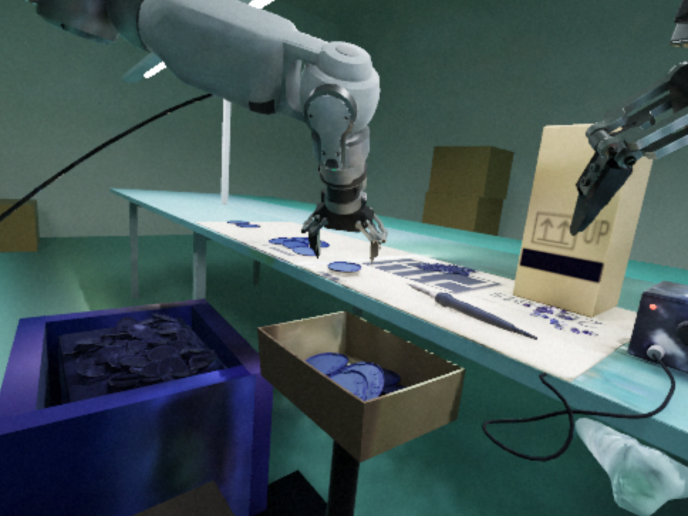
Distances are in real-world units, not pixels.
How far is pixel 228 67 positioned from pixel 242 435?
0.852 m

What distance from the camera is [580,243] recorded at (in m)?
0.582

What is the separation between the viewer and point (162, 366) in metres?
0.935

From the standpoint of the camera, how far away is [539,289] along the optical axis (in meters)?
0.631

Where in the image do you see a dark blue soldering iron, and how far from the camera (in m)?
(448, 300), 0.553 m

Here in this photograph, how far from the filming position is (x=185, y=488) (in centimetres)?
88.9

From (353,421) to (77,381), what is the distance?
81.2 centimetres

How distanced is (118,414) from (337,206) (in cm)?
63.3

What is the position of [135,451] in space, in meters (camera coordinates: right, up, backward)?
(-0.442, -0.410, -0.801)

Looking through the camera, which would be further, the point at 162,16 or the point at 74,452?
the point at 74,452

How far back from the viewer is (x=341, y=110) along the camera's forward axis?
40.0 centimetres

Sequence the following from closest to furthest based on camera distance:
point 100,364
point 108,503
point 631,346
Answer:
point 631,346 < point 108,503 < point 100,364

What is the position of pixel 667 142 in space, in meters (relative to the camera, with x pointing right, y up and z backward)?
(0.168, 0.060, -0.199)

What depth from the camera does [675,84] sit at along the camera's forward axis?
198mm

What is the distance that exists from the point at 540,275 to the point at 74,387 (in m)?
1.003

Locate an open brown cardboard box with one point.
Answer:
(358, 437)

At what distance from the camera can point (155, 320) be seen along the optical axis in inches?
47.21

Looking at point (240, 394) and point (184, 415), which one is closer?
point (184, 415)

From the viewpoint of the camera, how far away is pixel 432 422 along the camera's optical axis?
0.451 meters
